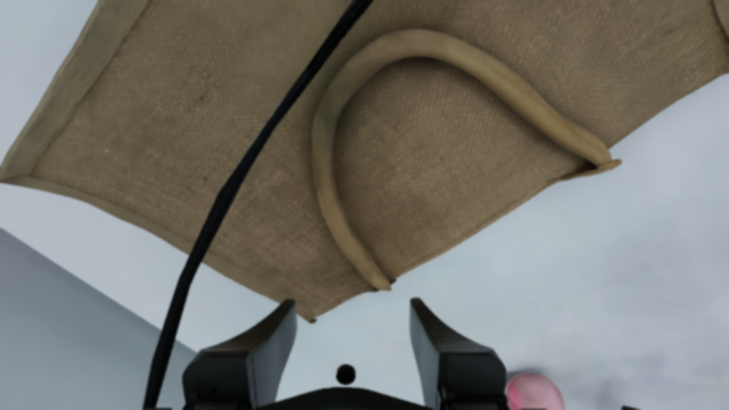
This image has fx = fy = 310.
Can you tell me which is farther away, pixel (264, 22) or pixel (13, 40)?
Answer:
pixel (13, 40)
Can you tell me which is farther away, pixel (682, 17) or pixel (427, 341)?
Answer:
pixel (682, 17)
Can you tell me which is farther away, pixel (429, 171) or pixel (590, 292)?
Answer:
pixel (590, 292)
What's the spatial distance between pixel (429, 171) and pixel (575, 198), in inches? Leave out the unit.
Answer:
5.7
Can you tell how far pixel (575, 198) is from the camera, in inches? Leave out the unit.
Answer:
10.3
How far is pixel (590, 292) away from pixel (264, 22), in inches? Leave out the unit.
Answer:
14.6
Let me check the distance from pixel (13, 40) to pixel (682, 17). [inches] Leave out the unit.
Answer:
17.0
